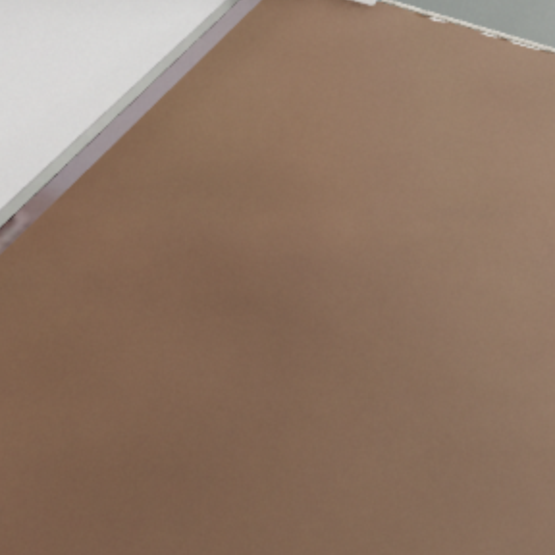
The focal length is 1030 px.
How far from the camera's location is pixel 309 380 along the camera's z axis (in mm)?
358

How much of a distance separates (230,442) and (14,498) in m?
0.065

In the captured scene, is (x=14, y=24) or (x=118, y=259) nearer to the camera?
(x=118, y=259)

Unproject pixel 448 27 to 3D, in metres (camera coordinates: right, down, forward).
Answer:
(0.088, -0.129, 0.520)

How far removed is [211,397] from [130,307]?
0.163ft

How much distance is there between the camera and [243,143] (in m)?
0.446

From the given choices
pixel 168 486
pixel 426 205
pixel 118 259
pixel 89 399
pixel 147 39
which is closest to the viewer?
pixel 168 486

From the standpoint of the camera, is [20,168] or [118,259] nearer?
[118,259]

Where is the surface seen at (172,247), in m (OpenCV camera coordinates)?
(-0.039, -0.012, 0.400)

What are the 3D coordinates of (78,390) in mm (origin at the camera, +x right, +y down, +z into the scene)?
(-64, 36, 352)

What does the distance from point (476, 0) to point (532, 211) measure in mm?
1640

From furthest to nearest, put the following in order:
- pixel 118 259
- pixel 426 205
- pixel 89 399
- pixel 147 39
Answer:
1. pixel 147 39
2. pixel 426 205
3. pixel 118 259
4. pixel 89 399

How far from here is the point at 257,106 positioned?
46.5 cm

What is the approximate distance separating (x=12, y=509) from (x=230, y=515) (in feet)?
0.207

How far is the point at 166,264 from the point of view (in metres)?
0.393

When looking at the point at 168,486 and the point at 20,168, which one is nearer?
the point at 168,486

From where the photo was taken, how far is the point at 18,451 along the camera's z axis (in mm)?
336

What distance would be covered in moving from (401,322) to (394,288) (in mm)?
17

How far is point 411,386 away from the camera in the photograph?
35.7cm

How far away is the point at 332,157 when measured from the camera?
0.442 m

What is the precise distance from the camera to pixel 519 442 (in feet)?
1.123

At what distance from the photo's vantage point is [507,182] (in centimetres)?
43.5
